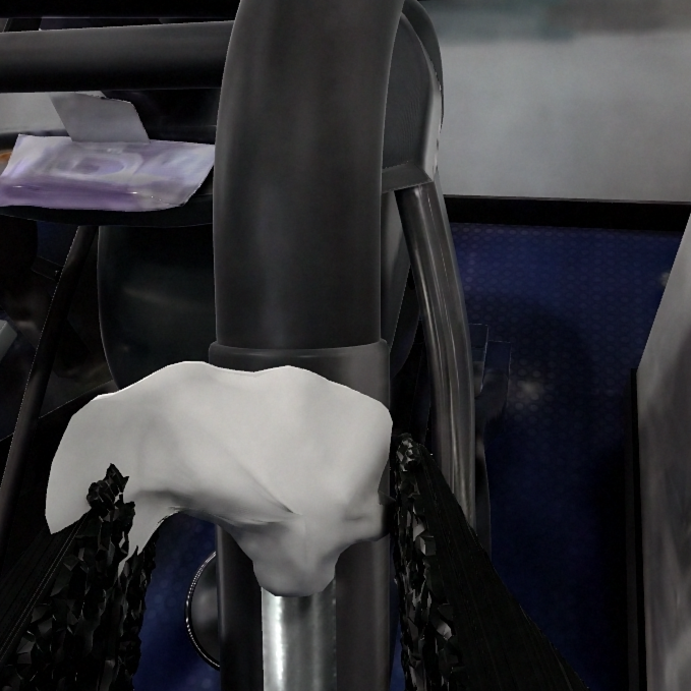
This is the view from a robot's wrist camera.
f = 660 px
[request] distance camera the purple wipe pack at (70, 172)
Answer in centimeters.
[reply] ~61.6 centimeters
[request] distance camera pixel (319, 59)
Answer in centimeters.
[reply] ~13.6 centimeters
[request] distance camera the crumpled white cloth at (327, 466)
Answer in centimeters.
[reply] ~9.6 centimeters
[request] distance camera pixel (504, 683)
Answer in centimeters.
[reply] ~6.4 centimeters
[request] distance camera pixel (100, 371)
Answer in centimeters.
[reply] ~181.6 centimeters
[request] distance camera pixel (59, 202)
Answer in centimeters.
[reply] ~60.9 centimeters
